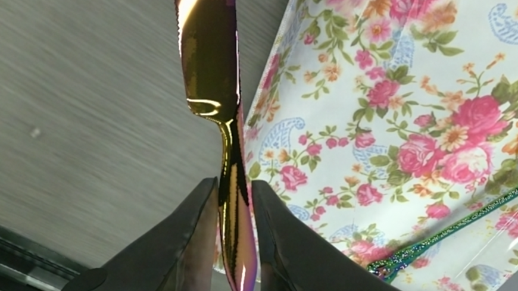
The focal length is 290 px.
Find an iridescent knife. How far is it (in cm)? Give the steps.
Location: (208, 90)
Endpoints: (186, 98), (241, 93)
Apparent size = √((241 - 186)² + (98 - 93)²) = 55 px
Actual size ≈ 1.9 cm
Distance = focal length · actual size / apparent size = 290 · 1.9 / 55 = 10.0 cm
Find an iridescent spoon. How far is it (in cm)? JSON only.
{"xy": [397, 257], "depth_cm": 21.7}
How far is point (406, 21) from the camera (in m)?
0.15
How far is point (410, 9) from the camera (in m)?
0.15
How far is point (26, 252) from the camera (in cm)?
26.6
